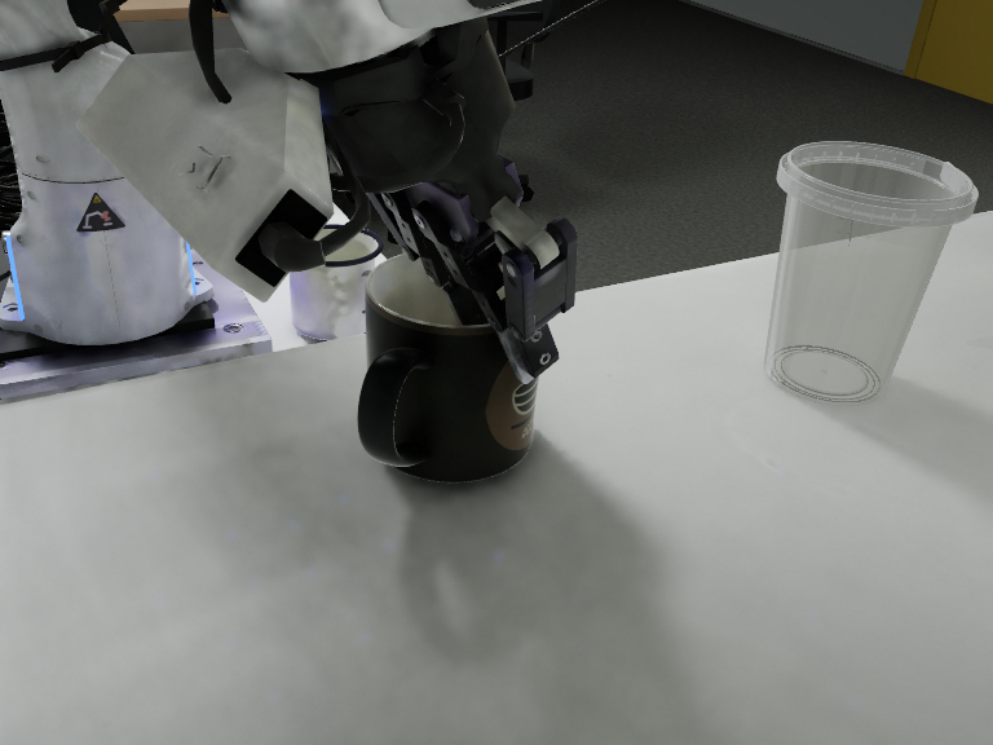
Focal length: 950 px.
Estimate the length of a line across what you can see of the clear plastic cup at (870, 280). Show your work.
Physical span ≈ 15.4 cm
Edge pixels: (862, 405), (880, 144)
Span in the image = √((880 − 862)² + (405 − 144)²) = 262 px
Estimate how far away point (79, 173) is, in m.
0.757
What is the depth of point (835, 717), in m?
0.365
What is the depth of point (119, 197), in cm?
78.1
